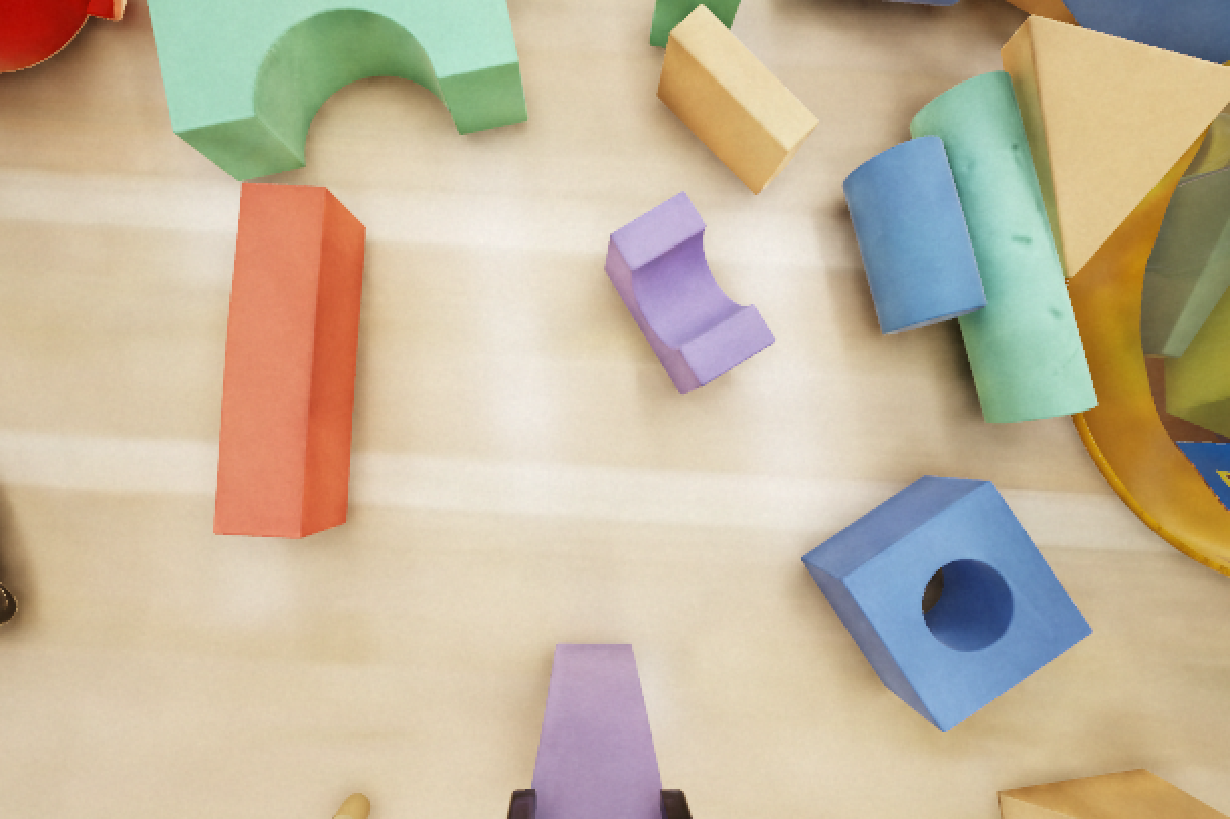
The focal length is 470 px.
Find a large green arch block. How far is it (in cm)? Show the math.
Position in the image: (226, 11)
Edge pixels: (163, 80), (507, 9)
Apparent size = sqrt((507 - 163)^2 + (80 - 9)^2) = 351 px
Physical size: about 15.0 cm
Distance = focal length * physical size / apparent size = 470 * 15.0 / 351 = 20.1 cm
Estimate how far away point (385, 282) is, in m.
0.236
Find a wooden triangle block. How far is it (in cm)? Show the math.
Position in the image: (1104, 149)
Edge pixels: (1006, 42), (1161, 179)
Apparent size = sqrt((1161 - 1006)^2 + (179 - 42)^2) = 207 px
Physical size: about 8.2 cm
Distance = focal length * physical size / apparent size = 470 * 8.2 / 207 = 18.6 cm
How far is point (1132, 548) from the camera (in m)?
0.232
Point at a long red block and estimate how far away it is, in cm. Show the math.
Position in the image: (290, 329)
Edge pixels: (279, 536), (302, 185)
Apparent size = sqrt((302 - 279)^2 + (536 - 185)^2) = 352 px
Physical size: about 14.8 cm
Distance = focal length * physical size / apparent size = 470 * 14.8 / 352 = 19.8 cm
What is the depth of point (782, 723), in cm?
22.9
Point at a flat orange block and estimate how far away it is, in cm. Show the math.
Position in the image: (749, 107)
Edge pixels: (668, 38), (790, 160)
Apparent size = sqrt((790 - 668)^2 + (160 - 38)^2) = 173 px
Physical size: about 7.6 cm
Distance = focal length * physical size / apparent size = 470 * 7.6 / 173 = 20.6 cm
